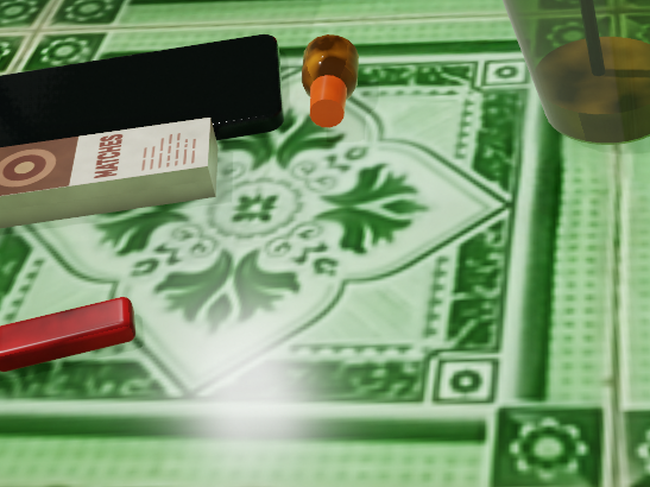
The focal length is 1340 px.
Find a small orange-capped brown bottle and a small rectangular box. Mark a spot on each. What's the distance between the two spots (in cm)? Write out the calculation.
Small orange-capped brown bottle: at (329, 52), depth ≈ 86.6 cm
Small rectangular box: at (152, 150), depth ≈ 82.0 cm
Offset across the image ≈ 12.2 cm
Depth offset = 86.6 - 82.0 = 4.6 cm
Distance = √(offset across the image² + depth offset²) = √(12.2² + 4.6²) = 13.0 cm
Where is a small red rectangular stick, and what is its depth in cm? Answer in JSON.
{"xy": [37, 335], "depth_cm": 71.1}
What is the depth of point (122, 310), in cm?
72.0
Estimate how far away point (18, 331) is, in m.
0.715
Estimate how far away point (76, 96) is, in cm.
89.9
